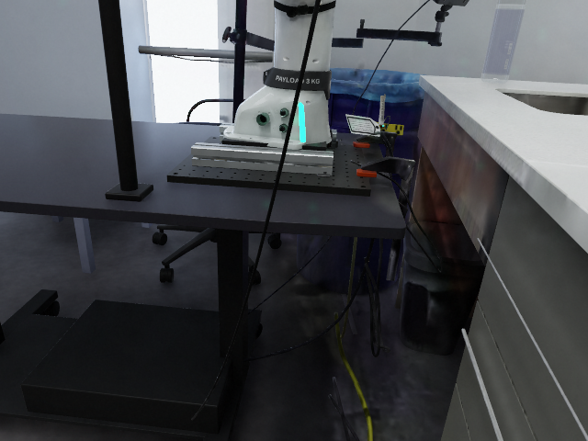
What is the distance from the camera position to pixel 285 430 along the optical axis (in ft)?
3.855

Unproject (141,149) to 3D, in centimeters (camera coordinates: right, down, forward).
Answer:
(-34.5, -16.1, 98.5)

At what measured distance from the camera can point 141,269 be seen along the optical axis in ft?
6.191

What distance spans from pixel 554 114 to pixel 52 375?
1.226 m

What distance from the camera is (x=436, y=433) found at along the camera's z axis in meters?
1.195

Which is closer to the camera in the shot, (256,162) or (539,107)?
(256,162)

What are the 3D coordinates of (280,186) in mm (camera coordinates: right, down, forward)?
(-24, -60, 779)

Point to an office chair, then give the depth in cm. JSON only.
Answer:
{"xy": [167, 272], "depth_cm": 177.4}

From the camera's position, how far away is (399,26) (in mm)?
1899

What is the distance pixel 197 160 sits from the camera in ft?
2.750

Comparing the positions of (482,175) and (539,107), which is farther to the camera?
(539,107)

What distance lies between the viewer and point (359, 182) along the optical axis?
2.628 feet

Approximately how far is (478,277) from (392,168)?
636 millimetres

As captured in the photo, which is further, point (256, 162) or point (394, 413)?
point (394, 413)

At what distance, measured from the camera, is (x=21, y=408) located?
1.070 meters

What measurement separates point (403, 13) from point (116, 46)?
1.580 meters

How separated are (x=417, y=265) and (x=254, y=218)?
0.795m

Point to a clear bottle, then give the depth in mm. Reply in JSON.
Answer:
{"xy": [499, 45], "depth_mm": 1208}

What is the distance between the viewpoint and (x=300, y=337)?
5.017 feet
